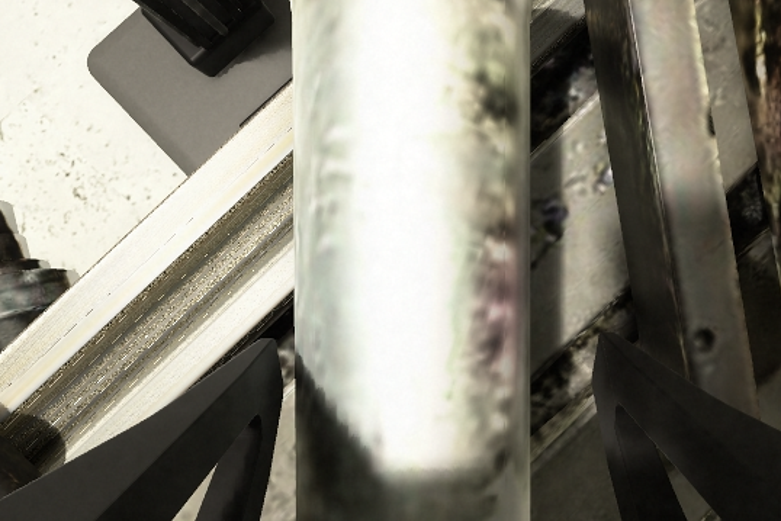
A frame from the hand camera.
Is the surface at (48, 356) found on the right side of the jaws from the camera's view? no
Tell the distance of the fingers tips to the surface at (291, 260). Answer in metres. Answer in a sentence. The distance from the fingertips to the surface at (291, 260) is 0.057 m.
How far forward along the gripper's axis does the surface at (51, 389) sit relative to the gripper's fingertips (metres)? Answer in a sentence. Looking down the gripper's axis, the fingertips are behind the surface at (51, 389) by 0.028 m.
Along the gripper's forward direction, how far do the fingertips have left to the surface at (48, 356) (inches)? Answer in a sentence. The approach-axis offset between the TCP and the surface at (48, 356) is 1.2 in.
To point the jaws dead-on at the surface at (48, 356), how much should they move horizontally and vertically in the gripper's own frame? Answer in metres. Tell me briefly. It's 0.103 m left and 0.021 m down.
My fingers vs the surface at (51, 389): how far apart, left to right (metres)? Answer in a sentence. Laterally, the surface at (51, 389) lies away from the gripper tips by 0.104 m left.
